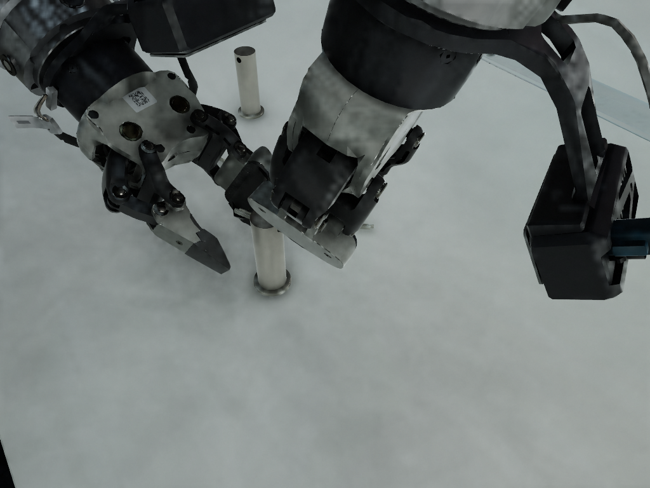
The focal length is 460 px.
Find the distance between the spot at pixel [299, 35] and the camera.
About 59.8 cm.

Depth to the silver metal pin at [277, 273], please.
About 30.6 cm.

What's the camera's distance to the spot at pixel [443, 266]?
About 34.0 cm.

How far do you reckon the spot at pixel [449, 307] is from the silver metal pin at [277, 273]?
About 12.0 cm.

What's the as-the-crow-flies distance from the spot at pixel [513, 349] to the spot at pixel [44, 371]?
About 29.1 cm.

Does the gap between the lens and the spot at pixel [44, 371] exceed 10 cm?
Yes.

